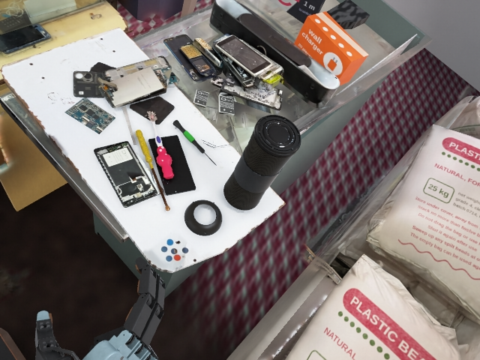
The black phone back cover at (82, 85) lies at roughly 86.3 centimetres from the camera.
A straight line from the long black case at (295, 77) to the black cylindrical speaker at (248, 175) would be 47.2 centimetres long.
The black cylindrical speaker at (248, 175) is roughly 8.0 centimetres across.
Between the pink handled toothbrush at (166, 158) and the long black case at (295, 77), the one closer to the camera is the pink handled toothbrush.
